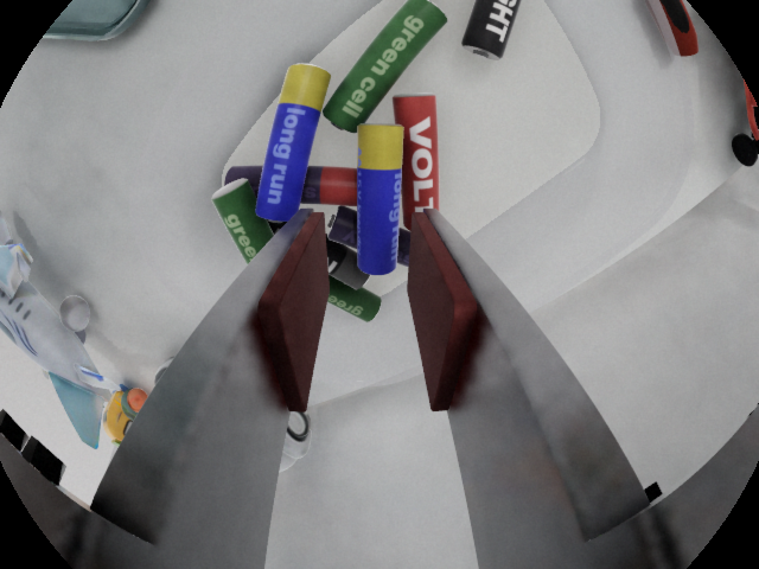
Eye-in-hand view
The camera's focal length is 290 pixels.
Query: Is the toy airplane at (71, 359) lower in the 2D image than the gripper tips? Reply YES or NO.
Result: YES.
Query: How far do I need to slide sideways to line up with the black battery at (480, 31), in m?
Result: right: 0.033
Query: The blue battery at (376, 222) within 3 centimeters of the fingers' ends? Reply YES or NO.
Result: YES.
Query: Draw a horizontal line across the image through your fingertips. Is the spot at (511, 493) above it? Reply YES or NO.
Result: NO.
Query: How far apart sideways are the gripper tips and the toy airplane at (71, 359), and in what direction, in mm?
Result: left: 223
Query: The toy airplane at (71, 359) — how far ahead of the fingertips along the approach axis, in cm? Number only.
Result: 1.2
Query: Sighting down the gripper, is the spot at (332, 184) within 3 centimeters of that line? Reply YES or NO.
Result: YES.
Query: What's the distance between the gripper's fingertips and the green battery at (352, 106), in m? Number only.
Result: 0.044
